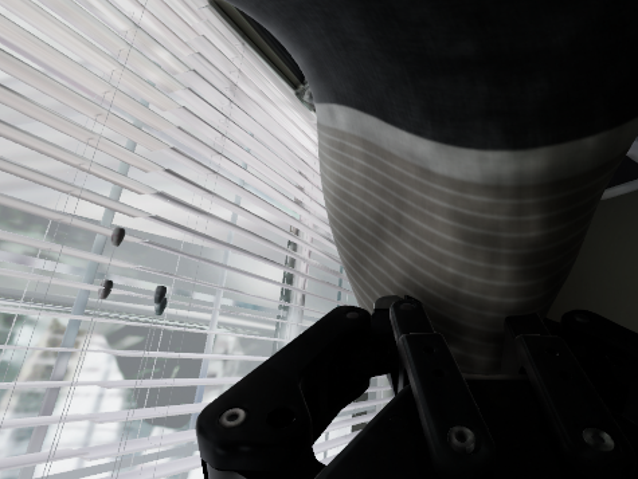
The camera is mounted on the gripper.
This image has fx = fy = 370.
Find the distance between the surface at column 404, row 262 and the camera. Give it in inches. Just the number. 5.3
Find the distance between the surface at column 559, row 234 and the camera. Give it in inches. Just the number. 4.2
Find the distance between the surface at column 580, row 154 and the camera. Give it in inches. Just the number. 3.9
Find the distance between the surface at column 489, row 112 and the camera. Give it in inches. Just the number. 3.7
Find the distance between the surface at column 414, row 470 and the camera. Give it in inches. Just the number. 2.7
